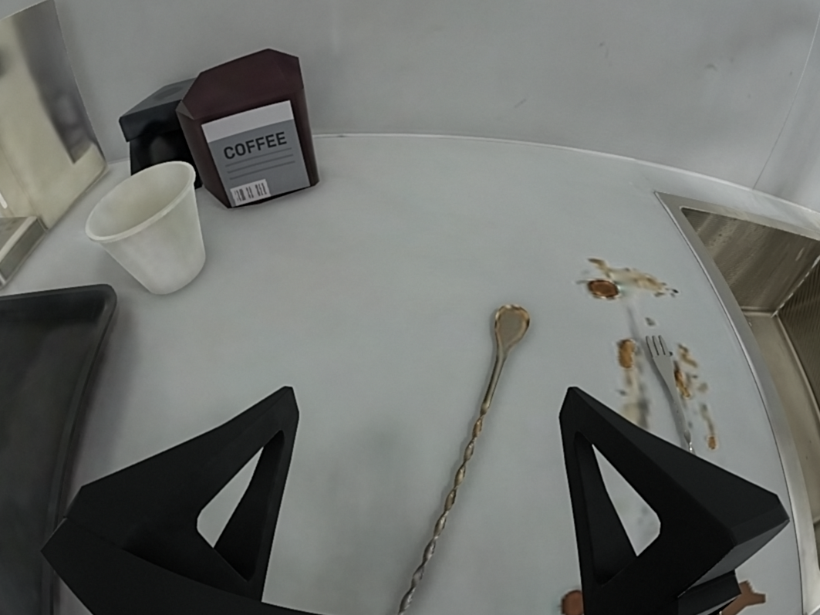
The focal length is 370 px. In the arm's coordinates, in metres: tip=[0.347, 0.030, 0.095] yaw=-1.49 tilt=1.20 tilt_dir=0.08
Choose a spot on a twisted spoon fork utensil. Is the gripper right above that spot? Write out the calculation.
Twisted spoon fork utensil: pixel (507, 315)
Where the gripper would land: (423, 463)
Offset right in the image ≈ 0.050 m
Offset up in the image ≈ 0.093 m
Image right, in the arm's axes = (cos(yaw), sin(yaw)) = (cos(-1.49), sin(-1.49)) = (0.081, -0.997)
Image up, in the arm's axes = (-sin(yaw), cos(yaw)) = (0.997, 0.081)
Move = offset right × image right + offset up × image up = 0.050 × (0.081, -0.997) + 0.093 × (0.997, 0.081) = (0.097, -0.042) m
Target = tip + move = (0.347, 0.030) + (0.097, -0.042) = (0.444, -0.012) m
Length of the move = √(0.097² + (-0.042)²) = 0.106 m
Lined up (within 0.02 m)? 0.106 ≥ 0.02, so no
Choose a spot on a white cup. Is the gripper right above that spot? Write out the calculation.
White cup: pixel (169, 253)
Where the gripper would land: (423, 463)
Offset right in the image ≈ -0.178 m
Offset up in the image ≈ 0.105 m
Image right, in the arm's axes = (cos(yaw), sin(yaw)) = (cos(-1.49), sin(-1.49)) = (0.081, -0.997)
Image up, in the arm's axes = (-sin(yaw), cos(yaw)) = (0.997, 0.081)
Move = offset right × image right + offset up × image up = -0.178 × (0.081, -0.997) + 0.105 × (0.997, 0.081) = (0.090, 0.186) m
Target = tip + move = (0.347, 0.030) + (0.090, 0.186) = (0.437, 0.216) m
Length of the move = √(0.090² + 0.186²) = 0.207 m
Lined up (within 0.02 m)? 0.207 ≥ 0.02, so no
